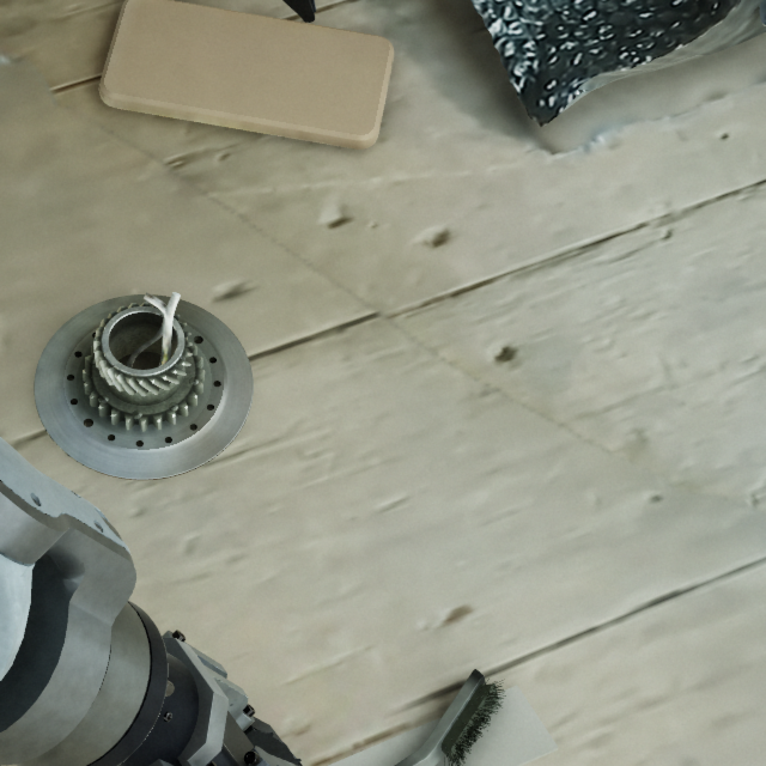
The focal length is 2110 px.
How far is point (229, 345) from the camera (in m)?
1.07
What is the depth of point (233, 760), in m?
0.79
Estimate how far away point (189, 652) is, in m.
0.80
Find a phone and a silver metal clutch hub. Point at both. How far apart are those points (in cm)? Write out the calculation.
Phone: pixel (156, 40), depth ~ 116.1 cm
Silver metal clutch hub: pixel (137, 397), depth ~ 102.7 cm
Gap across the image ~ 19.7 cm
Depth gap = 116.1 - 102.7 = 13.4 cm
Distance = sqrt(gap across the image**2 + depth gap**2) = sqrt(19.7**2 + 13.4**2) = 23.8 cm
